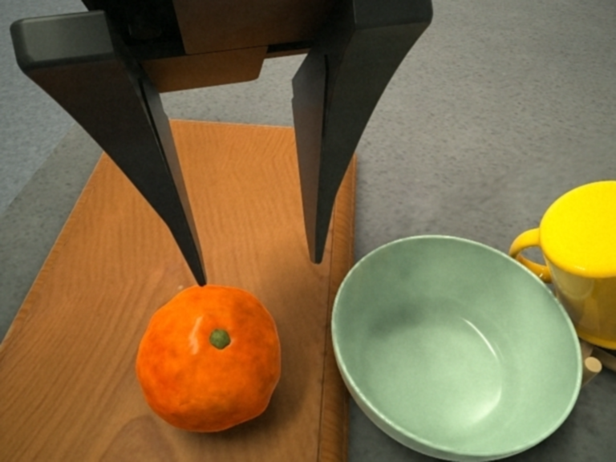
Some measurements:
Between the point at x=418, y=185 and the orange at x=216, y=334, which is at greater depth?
The point at x=418, y=185.

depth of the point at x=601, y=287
26.0 centimeters.

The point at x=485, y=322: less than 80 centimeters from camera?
Yes.

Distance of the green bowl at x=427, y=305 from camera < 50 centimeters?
Yes.

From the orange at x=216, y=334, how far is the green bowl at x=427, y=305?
16.9 centimeters.

